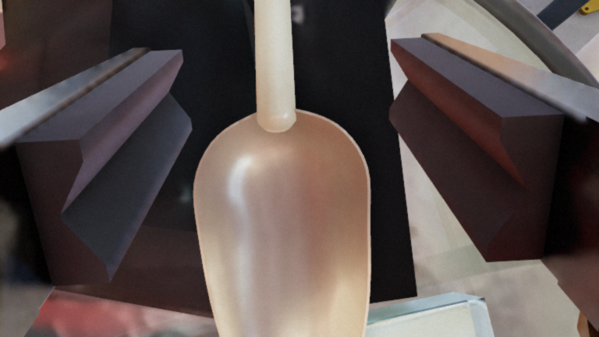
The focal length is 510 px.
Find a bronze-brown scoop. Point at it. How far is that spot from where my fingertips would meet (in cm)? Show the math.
Where the fingertips would meet: pixel (288, 82), depth ≈ 12.9 cm
Bronze-brown scoop: pixel (295, 276), depth ≈ 20.1 cm
Ahead = object depth - fingertip depth = 20.1 - 12.9 = 7.2 cm
Right of the fingertips ≈ 0.1 cm
Down from the fingertips ≈ 6.4 cm
Distance = √(ahead² + right² + down²) = √(7.2² + 0.1² + 6.4²) = 9.6 cm
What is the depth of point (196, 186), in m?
0.184
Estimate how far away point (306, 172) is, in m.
0.205
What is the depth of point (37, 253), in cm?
6.4
